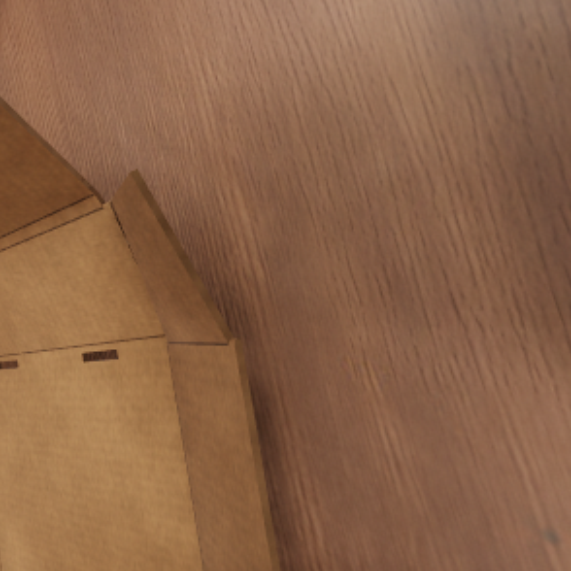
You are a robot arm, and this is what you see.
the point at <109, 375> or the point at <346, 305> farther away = point at <109, 375>
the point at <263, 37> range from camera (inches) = 5.7
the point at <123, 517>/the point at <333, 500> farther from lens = point at <123, 517>
